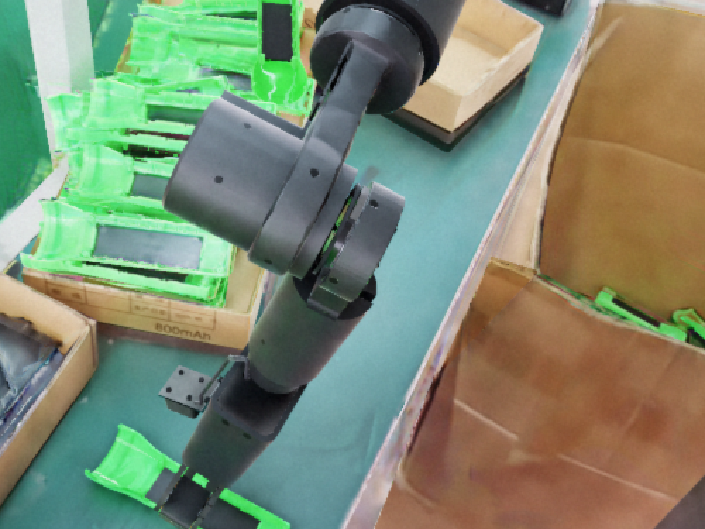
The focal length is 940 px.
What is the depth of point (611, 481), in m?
1.140
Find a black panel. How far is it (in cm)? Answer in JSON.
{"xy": [272, 44], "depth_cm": 92.8}
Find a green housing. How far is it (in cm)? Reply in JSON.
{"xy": [124, 457], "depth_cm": 80.2}
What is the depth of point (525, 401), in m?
1.099
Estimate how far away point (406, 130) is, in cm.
111.1
